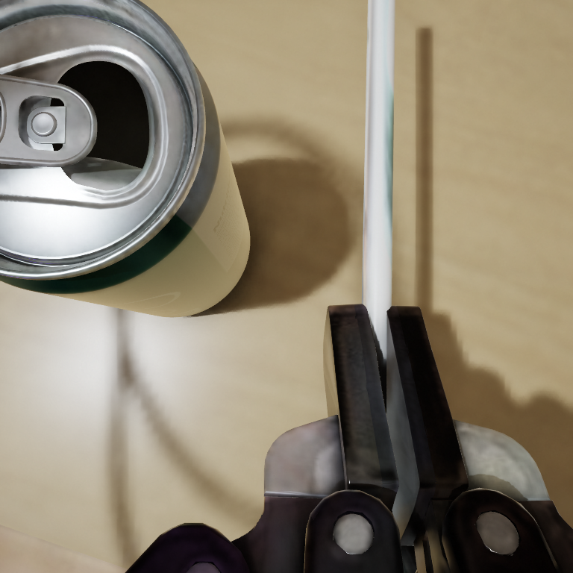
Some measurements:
**Tell me the distance from the camera to the spot at pixel (272, 171). Measure in cm. Digits only.**
18.9

**Tell me the distance from the camera to the white straw @ (379, 56). Measure in cm. Digits only.**
9.7

**Tell me the distance from the camera to the spot at pixel (398, 151). Measure in cm. Digits only.**
19.1

**Tell me the distance from the camera to the spot at pixel (223, 421). Measure in cm. Digits only.**
17.8

**Tell me the distance from the camera to the spot at pixel (30, 16). Measure in cm. Digits only.**
8.8

**Tell me the distance from the camera to the spot at pixel (572, 151). Measure in cm. Digits only.**
19.2

